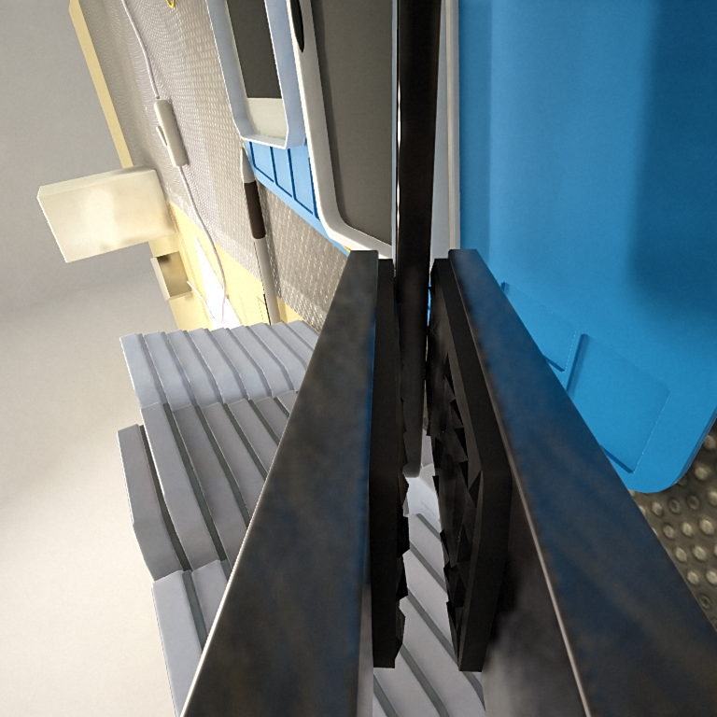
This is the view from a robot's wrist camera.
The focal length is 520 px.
The actual distance between the grey pen at [248, 193] and the point at [630, 135] is close to 0.284 meters.
Between the white carton at [87, 220] and the grey pen at [248, 193], the greater distance from the camera belongs to the white carton.
Relative to the camera, the point at [108, 63] sits at a depth of 0.876 meters.
Judging by eye, the point at [602, 374] is 0.136 meters from the camera.
The photo places the point at [671, 427] at a depth of 0.120 meters.
From the camera's viewpoint, the closer of the point at [630, 135] and the point at [156, 27] is the point at [630, 135].
From where the picture was taken, the point at [260, 97] is about 0.274 meters away.
